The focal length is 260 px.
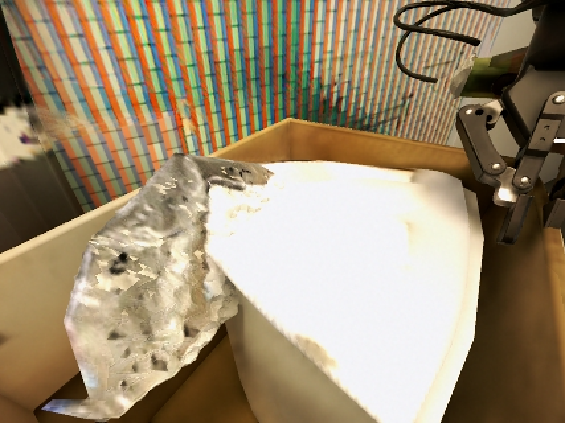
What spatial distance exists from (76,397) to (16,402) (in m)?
0.06

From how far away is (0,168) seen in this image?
41.3 cm

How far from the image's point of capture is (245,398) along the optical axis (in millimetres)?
356

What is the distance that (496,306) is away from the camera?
199 mm

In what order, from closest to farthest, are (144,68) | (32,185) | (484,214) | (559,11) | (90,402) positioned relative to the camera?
(90,402) → (559,11) → (484,214) → (32,185) → (144,68)

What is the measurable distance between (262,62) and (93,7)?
0.36 m

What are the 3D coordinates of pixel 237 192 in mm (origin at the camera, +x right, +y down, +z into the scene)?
(-32, -13, 177)

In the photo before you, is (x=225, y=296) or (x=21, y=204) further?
(x=21, y=204)

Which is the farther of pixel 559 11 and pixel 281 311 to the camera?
pixel 559 11

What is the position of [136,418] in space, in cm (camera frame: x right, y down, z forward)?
(-18.2, 25.6, 31.0)

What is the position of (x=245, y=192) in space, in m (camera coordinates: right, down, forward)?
(-0.027, -0.014, 0.184)

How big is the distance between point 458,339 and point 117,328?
177 millimetres

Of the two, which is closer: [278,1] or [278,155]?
[278,155]

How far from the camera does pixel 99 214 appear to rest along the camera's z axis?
0.635 ft

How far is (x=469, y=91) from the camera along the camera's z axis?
30.0 centimetres

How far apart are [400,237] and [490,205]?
0.537 ft

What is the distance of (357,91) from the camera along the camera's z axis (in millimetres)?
863

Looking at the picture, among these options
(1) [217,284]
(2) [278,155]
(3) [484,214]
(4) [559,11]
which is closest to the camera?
(1) [217,284]

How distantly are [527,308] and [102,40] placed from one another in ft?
2.26

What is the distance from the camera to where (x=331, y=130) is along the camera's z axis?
1.132 ft

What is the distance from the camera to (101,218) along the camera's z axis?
195 mm

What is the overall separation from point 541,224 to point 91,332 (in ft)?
0.90

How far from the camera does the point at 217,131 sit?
679 mm
